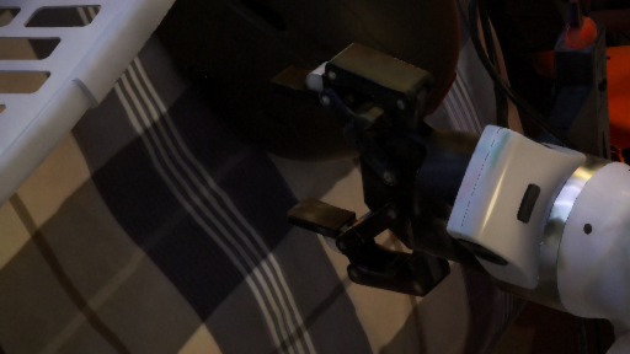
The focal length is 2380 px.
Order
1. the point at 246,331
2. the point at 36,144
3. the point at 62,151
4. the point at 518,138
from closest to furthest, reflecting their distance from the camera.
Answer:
1. the point at 518,138
2. the point at 36,144
3. the point at 62,151
4. the point at 246,331

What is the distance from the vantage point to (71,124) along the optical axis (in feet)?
4.995

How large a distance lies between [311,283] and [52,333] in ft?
0.931

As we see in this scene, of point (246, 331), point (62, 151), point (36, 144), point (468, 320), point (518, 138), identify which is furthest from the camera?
point (468, 320)

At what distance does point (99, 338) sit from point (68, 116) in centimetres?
35.0

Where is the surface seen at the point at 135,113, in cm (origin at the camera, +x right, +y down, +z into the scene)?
(-14.2, -5.0, 188.2)

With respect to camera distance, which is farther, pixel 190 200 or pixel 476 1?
pixel 190 200

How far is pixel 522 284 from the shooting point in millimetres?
1293

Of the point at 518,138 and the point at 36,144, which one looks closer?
the point at 518,138

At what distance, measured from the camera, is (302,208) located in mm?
1446

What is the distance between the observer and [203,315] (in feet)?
6.244

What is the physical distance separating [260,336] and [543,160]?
0.720m

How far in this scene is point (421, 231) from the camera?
1.338m

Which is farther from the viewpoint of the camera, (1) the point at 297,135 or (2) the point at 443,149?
(1) the point at 297,135

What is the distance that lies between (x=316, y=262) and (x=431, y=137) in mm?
676

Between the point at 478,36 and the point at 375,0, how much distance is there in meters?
0.576

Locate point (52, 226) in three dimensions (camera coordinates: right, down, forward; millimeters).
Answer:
(-201, 38, 1813)

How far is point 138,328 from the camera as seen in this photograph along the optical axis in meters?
1.854

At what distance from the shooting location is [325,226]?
4.680ft

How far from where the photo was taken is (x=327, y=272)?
6.638 ft

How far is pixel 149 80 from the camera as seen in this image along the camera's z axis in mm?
1898

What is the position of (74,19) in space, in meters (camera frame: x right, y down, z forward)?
(-0.185, -0.121, 1.824)

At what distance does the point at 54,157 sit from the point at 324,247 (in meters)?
0.301
